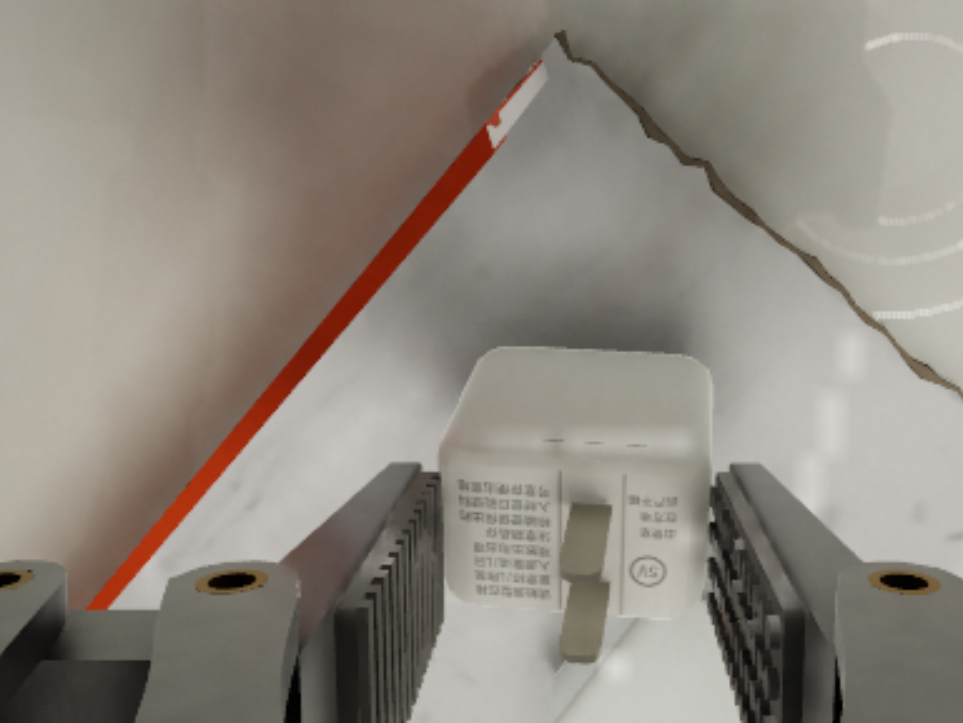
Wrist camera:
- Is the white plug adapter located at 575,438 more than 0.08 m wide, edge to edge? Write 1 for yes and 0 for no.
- 0
